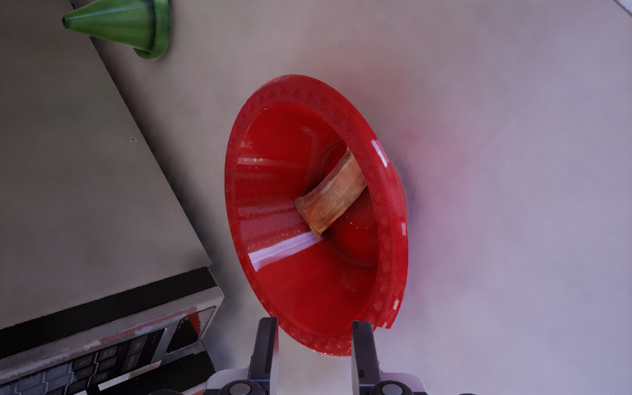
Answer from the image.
distance from fingertips to the red bowl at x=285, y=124? Roughly is fine. Tell me briefly.
That's about 6 in.

does the tool need to go right to center on the tan curved strip
Yes or no?
Yes.

Horizontally speaking, is the green cone funnel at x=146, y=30 right of the tool tip? Yes or no?
No.

Tell me whether the point at x=157, y=0 is left or right of the end effector. Tell me briefly.
The answer is left.

Point the gripper at the green cone funnel: going by the camera picture, up or down? Tell me briefly.
Needs to go up.

The point at x=519, y=97, left of the hand or right of it? Tell me briefly.
Going by the photo, right.

Quick check: fingertips to the tan curved strip, along the approach axis, how far? Roughly is fine. Tell me briefly.
Something like 5 in.

Would the hand remain short of the green cone funnel following a 30 in forward move along its axis? Yes or no?
No.

